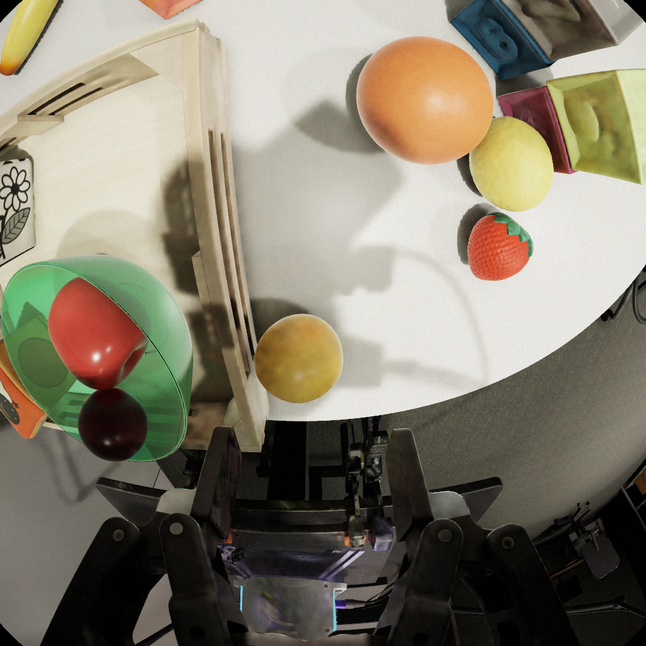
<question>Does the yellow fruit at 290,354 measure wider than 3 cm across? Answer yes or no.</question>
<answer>Yes</answer>
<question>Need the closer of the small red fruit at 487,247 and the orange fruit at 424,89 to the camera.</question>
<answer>orange fruit</answer>
